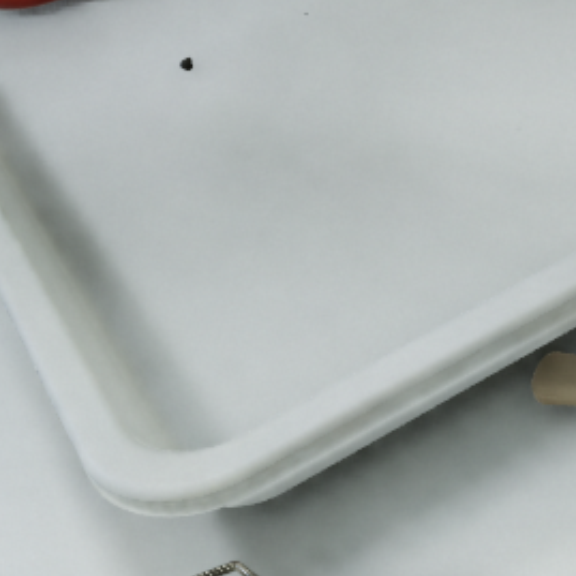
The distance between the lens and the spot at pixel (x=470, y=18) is 20in.
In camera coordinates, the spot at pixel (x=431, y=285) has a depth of 17in.
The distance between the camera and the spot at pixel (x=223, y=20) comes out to 22in.
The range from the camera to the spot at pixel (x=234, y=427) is 16in.
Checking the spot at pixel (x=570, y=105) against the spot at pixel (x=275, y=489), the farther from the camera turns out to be the spot at pixel (x=570, y=105).
